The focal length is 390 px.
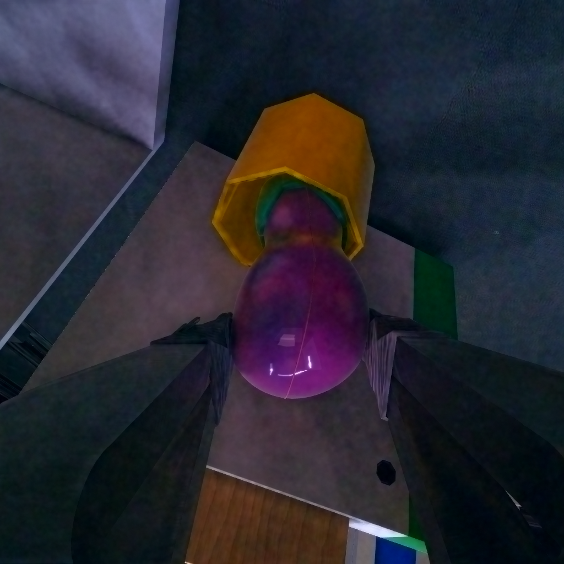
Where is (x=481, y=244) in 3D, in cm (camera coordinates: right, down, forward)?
(10.3, -2.0, 20.1)

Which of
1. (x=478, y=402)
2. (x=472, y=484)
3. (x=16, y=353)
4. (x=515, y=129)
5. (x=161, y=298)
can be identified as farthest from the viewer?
(x=16, y=353)

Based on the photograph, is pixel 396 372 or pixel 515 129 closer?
pixel 396 372

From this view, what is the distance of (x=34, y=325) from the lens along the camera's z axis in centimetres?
41.7

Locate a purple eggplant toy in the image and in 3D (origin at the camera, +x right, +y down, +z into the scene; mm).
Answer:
(302, 233), at (6, -14, 109)

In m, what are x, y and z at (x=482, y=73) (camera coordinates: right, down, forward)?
(0.074, -0.077, 0.143)

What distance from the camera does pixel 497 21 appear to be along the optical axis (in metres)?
0.130

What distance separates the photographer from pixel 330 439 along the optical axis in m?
0.127

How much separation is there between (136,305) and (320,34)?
0.392 feet

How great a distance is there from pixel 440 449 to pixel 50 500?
0.225ft

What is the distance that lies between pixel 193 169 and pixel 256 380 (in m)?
0.108

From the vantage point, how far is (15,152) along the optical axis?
15.8 centimetres

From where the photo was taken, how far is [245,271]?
0.151 metres

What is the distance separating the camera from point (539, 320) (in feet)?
0.768

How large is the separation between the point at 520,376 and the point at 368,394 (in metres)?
0.088

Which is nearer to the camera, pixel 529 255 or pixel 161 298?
pixel 161 298

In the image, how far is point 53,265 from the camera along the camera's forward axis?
13.8 cm

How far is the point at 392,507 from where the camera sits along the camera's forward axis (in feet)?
0.404
